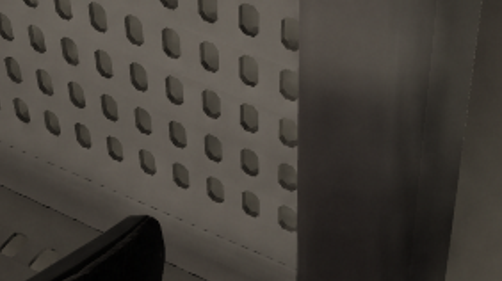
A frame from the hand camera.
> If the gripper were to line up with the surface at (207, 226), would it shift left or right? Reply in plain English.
To grasp the surface at (207, 226), the jaws have to slide left.
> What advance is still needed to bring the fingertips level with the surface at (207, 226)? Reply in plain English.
Depth-wise, along the approach, the surface at (207, 226) lies in front of the fingers by 6.4 centimeters.
